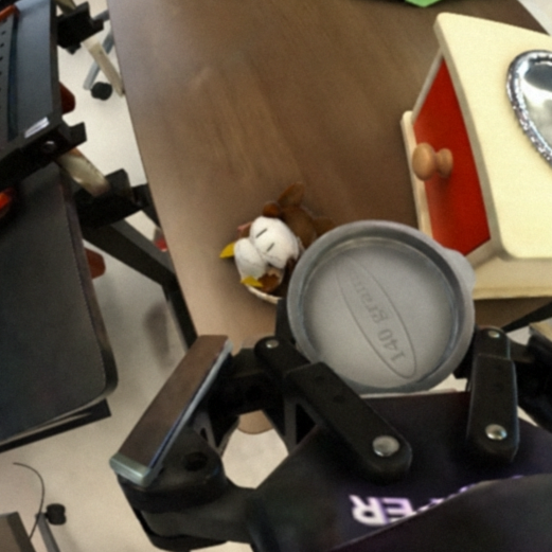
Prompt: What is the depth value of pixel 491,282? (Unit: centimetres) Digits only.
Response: 21.4

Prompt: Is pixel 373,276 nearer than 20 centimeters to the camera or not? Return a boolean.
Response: true

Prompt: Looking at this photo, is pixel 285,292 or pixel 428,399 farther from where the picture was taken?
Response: pixel 285,292

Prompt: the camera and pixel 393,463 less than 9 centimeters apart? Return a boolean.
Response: true

